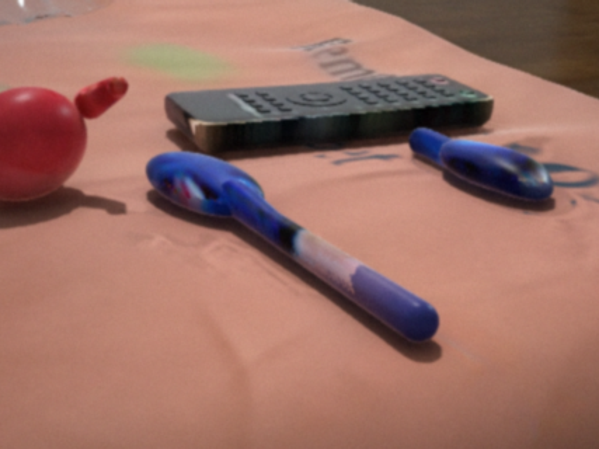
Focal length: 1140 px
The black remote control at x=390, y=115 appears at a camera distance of 0.580 meters.
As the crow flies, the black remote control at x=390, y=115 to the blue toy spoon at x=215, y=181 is 0.158 meters.
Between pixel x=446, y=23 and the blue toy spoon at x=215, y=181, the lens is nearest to the blue toy spoon at x=215, y=181.
